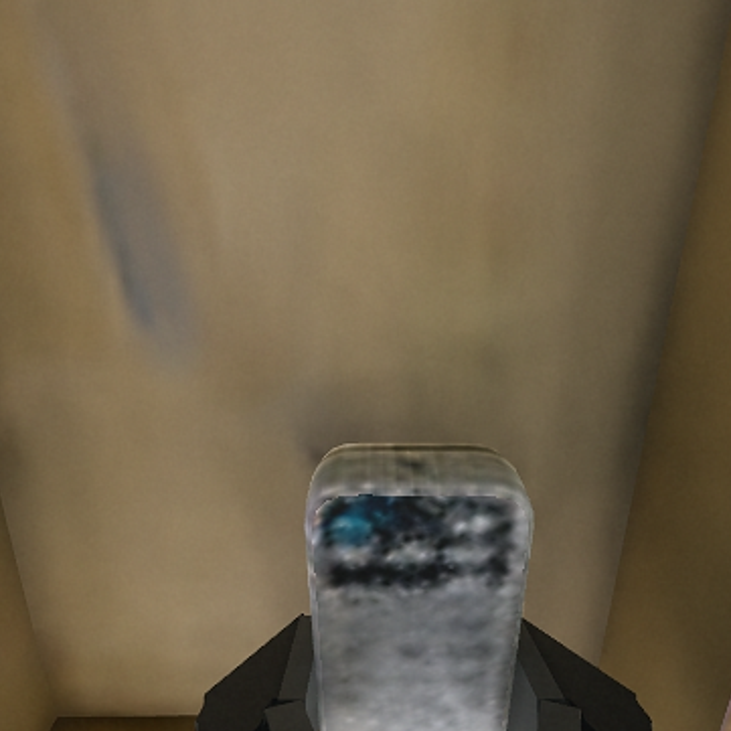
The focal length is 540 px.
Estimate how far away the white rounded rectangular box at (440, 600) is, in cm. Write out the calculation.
Physical size ≈ 5.0 cm
Edge pixels: (310, 600), (524, 600)
Size in pixels = 524 − 310 = 214 px
Distance = focal length × physical size ÷ size in pixels = 540 × 5.0 ÷ 214 = 12.6 cm
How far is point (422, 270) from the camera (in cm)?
15.7
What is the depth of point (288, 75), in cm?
13.9
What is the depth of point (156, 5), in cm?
13.3
